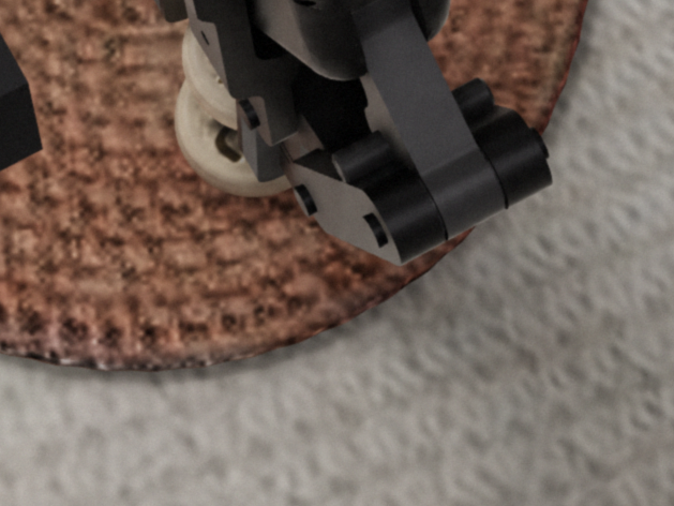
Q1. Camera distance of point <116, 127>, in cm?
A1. 70 cm or so.

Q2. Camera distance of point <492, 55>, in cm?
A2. 70 cm or so.

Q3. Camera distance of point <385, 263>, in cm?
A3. 69 cm or so.

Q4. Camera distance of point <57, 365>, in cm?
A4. 69 cm or so.

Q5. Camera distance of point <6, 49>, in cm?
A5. 49 cm or so.

